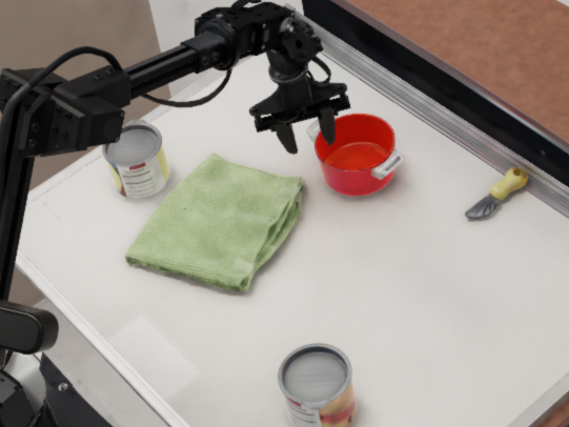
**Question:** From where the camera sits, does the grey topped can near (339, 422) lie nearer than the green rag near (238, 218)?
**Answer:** Yep

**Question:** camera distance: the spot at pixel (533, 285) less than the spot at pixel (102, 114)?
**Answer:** Nope

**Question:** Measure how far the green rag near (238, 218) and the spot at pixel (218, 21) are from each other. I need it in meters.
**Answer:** 0.27 m

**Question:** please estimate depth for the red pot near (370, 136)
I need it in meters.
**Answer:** 1.45 m

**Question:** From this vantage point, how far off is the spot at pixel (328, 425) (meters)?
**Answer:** 1.20 m

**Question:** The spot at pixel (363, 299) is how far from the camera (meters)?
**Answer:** 1.32 m

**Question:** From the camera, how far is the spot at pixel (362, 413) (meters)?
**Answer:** 1.23 m

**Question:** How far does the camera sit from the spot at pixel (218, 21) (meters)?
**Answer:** 1.18 m

